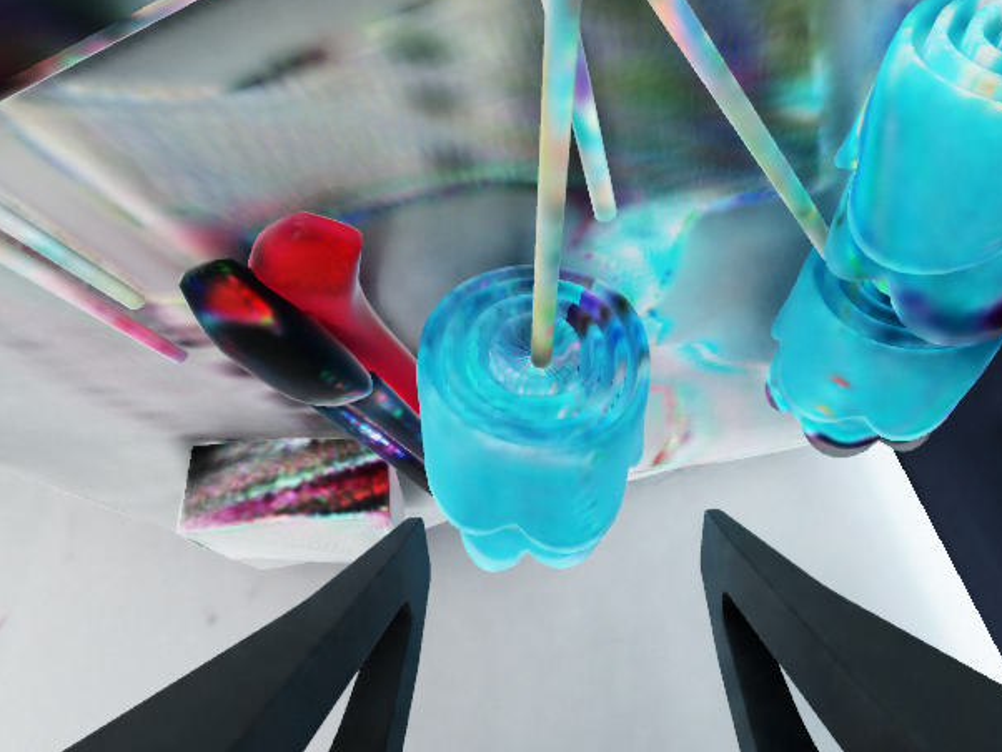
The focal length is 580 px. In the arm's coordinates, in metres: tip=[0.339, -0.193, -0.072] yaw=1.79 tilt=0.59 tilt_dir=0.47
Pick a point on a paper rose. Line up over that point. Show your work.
Paper rose: at (535, 381)
Spot straight below the gripper: (559, 512)
Error right in the image ≈ -0.001 m
Error up in the image ≈ 0.021 m
Image right, in the arm's axes = (cos(yaw), sin(yaw)) = (cos(1.79), sin(1.79)) = (-0.217, 0.976)
Image up, in the arm's axes = (-sin(yaw), cos(yaw)) = (-0.976, -0.217)
Move = error right × image right + error up × image up = -0.001 × (-0.217, 0.976) + 0.021 × (-0.976, -0.217) = (-0.020, -0.006) m
Target = tip + move = (0.339, -0.193) + (-0.020, -0.006) = (0.319, -0.199) m
Length of the move = √((-0.020)² + (-0.006)²) = 0.021 m
Lined up before the move (within 0.02 m)? 0.021 ≥ 0.02, so no
